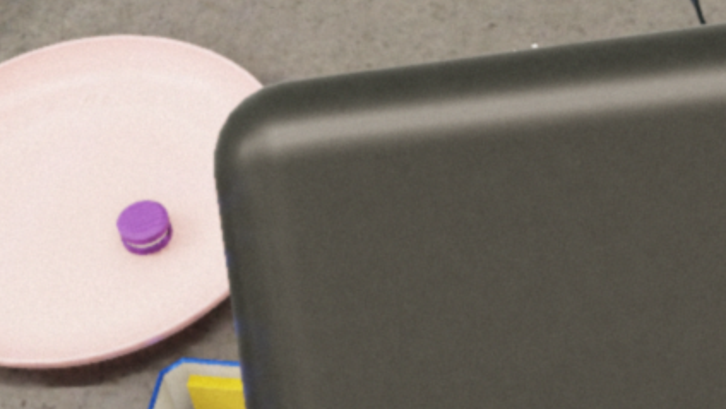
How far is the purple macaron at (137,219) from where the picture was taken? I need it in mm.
roughly 939 mm
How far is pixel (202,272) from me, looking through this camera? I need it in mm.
roughly 931 mm
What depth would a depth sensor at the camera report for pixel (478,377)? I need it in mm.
roughly 367 mm
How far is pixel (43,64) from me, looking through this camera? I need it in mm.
roughly 1034 mm
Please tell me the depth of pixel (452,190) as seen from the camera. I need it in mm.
roughly 365 mm
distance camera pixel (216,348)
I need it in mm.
roughly 907 mm
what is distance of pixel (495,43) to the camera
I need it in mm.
roughly 1030 mm
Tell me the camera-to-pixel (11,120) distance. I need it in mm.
roughly 1025 mm
